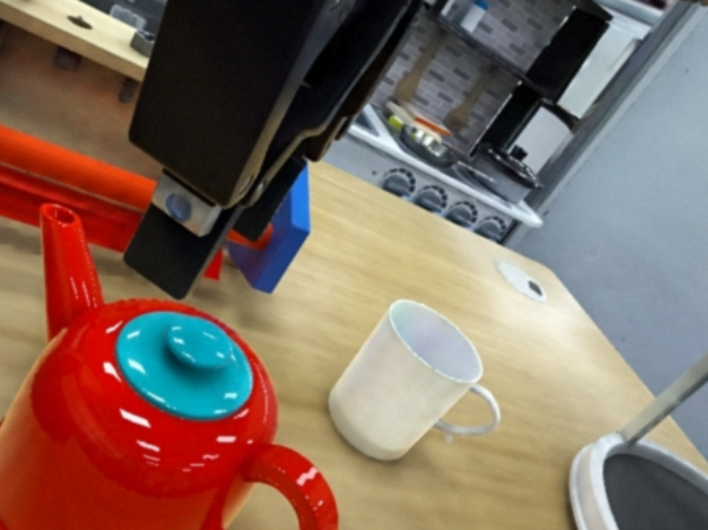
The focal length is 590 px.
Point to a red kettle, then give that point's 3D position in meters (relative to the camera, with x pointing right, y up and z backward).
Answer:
(108, 508), at (-0.084, -0.083, -0.200)

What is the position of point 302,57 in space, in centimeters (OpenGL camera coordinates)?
(-1.0, 3.9, -10.9)

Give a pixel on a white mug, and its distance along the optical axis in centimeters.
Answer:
[367, 407], 36.9 centimeters

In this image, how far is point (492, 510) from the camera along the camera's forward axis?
410mm

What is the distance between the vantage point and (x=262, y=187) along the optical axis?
156 mm

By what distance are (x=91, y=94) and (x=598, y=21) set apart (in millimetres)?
1004

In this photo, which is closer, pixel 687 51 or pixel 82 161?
pixel 82 161

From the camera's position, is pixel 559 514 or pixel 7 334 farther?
pixel 559 514

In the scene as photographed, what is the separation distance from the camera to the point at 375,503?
35.4 cm

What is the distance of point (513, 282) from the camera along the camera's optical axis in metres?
0.832

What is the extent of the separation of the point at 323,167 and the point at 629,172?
36.91 inches

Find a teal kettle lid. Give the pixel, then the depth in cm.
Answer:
[203,383], 22.4 cm

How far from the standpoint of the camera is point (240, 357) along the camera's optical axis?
9.83 inches

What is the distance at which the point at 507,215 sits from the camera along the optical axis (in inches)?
42.96

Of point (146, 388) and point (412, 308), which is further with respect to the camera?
point (412, 308)

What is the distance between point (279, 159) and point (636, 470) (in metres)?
0.517

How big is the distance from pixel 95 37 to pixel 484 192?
0.826 m

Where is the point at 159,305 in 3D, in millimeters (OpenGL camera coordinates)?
(-84, -18, -253)

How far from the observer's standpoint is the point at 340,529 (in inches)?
12.75

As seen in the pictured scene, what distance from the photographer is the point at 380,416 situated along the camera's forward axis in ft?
1.200
